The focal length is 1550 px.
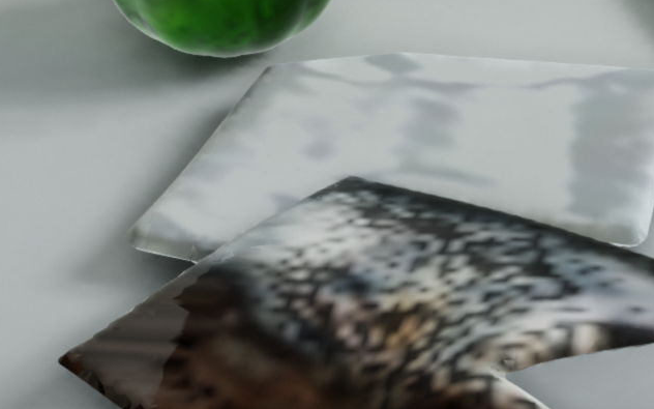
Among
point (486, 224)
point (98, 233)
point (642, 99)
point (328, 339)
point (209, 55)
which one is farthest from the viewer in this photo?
point (209, 55)

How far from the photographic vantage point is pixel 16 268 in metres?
0.322

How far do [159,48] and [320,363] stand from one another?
0.150 metres

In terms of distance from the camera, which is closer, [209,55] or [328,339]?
[328,339]

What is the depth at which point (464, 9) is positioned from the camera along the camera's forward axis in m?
0.410

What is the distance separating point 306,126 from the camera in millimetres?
345

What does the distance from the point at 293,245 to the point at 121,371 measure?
0.045m

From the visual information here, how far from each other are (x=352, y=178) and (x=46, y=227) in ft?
0.220

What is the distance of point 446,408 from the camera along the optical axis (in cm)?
24.5

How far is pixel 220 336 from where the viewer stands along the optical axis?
0.904 ft

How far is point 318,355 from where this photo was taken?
27.0 centimetres

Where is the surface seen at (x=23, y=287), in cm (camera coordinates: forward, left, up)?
(31.7, 6.2, -1.7)

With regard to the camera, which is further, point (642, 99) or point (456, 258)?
point (642, 99)

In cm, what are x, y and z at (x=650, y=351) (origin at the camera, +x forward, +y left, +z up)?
(29.8, -6.2, -2.8)

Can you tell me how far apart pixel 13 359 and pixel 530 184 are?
0.115 metres

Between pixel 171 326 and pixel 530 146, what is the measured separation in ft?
0.339

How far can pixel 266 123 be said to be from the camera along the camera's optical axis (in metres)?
0.346

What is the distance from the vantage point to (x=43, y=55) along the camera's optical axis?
39.4 centimetres

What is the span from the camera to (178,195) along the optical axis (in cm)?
32.4

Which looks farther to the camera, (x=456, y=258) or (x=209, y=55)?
(x=209, y=55)

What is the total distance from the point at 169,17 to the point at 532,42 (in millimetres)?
94

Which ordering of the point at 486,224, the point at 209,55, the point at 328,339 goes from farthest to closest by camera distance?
the point at 209,55 > the point at 486,224 > the point at 328,339

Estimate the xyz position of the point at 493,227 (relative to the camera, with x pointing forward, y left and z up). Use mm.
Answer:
(298, -32, -4)
